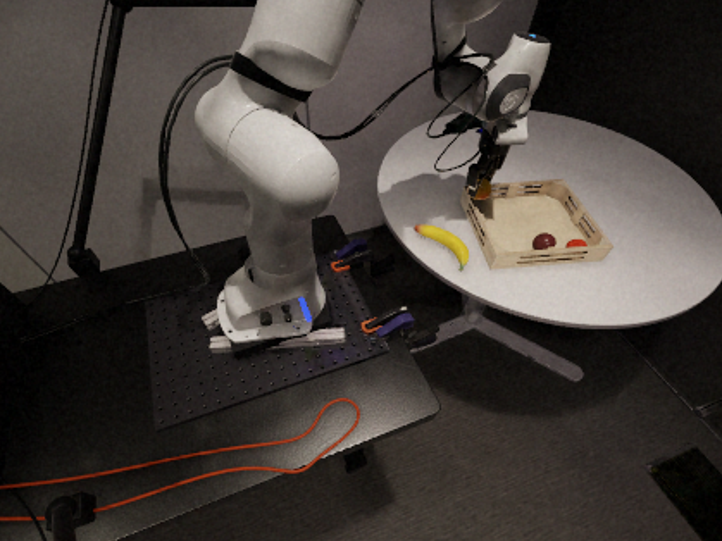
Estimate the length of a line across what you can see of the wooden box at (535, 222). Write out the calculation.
Physical size: about 31.2 cm
Opposite edges: (472, 228), (593, 218)
Apparent size = sqrt((593 - 472)^2 + (228 - 218)^2) = 121 px
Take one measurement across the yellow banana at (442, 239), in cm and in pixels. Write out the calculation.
Physical size: about 15.4 cm
Opposite edges: (425, 224), (467, 261)
Apparent size = sqrt((467 - 425)^2 + (261 - 224)^2) = 56 px
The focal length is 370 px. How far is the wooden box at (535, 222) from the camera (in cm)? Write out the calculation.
Depth = focal length * physical size / apparent size = 370 * 31.2 / 121 = 95.4 cm
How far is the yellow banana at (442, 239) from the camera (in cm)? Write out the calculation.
Depth = focal length * physical size / apparent size = 370 * 15.4 / 56 = 101.8 cm
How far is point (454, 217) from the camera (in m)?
1.062
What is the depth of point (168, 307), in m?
0.805
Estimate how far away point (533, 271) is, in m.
0.941
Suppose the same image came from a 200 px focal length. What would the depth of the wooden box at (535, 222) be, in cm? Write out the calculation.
Depth = focal length * physical size / apparent size = 200 * 31.2 / 121 = 51.6 cm
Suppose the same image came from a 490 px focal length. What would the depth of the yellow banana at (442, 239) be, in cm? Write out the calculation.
Depth = focal length * physical size / apparent size = 490 * 15.4 / 56 = 134.8 cm
